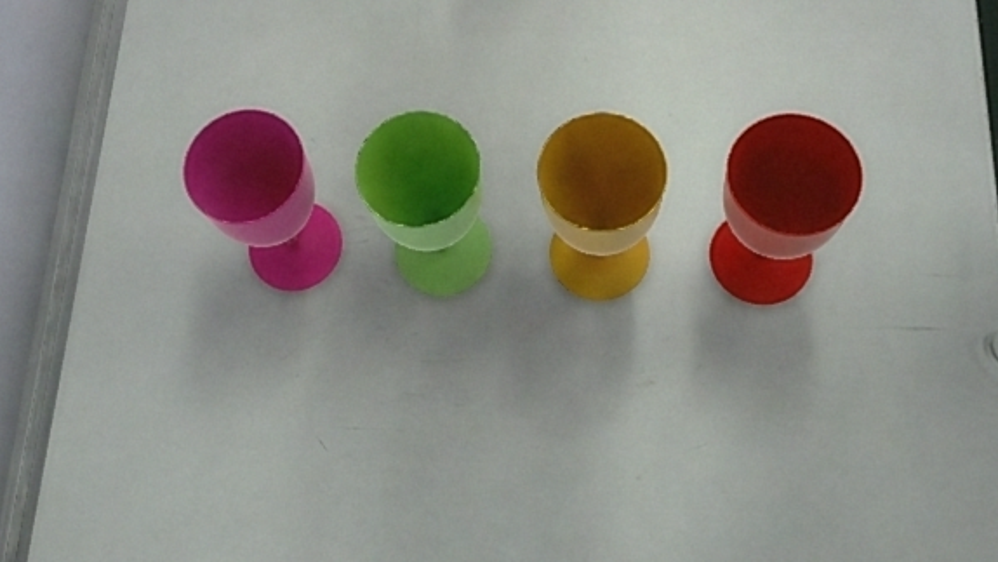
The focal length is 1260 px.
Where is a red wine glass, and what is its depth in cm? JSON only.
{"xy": [791, 160], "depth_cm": 86.2}
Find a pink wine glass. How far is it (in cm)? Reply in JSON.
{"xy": [244, 192], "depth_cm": 92.9}
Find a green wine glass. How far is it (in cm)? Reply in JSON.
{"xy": [428, 178], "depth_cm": 91.4}
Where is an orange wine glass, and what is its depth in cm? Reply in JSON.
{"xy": [597, 183], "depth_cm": 89.8}
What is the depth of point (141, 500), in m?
0.938
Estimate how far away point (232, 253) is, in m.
1.004
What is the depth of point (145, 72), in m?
1.078
